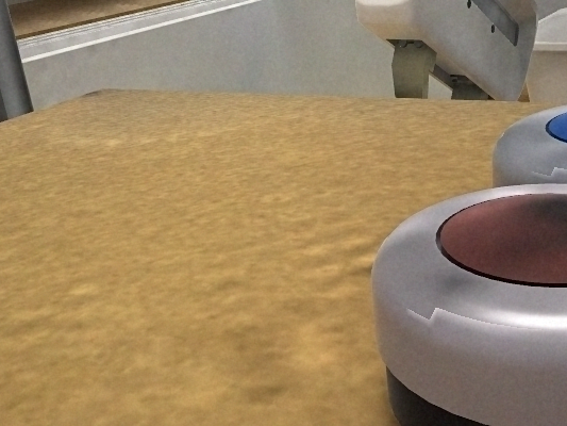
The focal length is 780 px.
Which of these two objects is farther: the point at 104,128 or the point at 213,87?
the point at 213,87

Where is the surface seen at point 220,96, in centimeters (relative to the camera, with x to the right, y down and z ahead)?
(-3.8, -7.1, 47.7)

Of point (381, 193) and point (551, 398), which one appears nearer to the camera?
point (551, 398)

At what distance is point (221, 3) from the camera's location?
2.333ft

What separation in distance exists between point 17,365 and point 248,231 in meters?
0.094

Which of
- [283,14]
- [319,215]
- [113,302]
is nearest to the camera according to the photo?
[113,302]

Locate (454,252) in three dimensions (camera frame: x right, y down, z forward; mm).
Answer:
(33, 8, 151)

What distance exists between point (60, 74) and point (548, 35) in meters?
0.887

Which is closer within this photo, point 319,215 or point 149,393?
point 149,393

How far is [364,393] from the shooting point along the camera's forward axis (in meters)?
0.176

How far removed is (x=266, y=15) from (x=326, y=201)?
19.31 inches

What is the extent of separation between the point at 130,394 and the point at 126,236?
10.3 cm

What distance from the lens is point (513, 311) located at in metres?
0.131

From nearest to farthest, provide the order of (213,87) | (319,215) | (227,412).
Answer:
(227,412) < (319,215) < (213,87)

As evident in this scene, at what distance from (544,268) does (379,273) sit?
3.3 centimetres

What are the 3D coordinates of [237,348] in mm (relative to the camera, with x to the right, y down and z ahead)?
(-12, 35, 201)

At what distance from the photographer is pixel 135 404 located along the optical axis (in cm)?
18.4

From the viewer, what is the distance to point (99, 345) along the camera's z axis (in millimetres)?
212

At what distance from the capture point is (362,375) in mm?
183

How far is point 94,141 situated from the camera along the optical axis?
41.4cm

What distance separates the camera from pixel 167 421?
0.176m

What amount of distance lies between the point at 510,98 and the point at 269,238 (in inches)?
13.55

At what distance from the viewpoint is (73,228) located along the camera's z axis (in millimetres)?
297
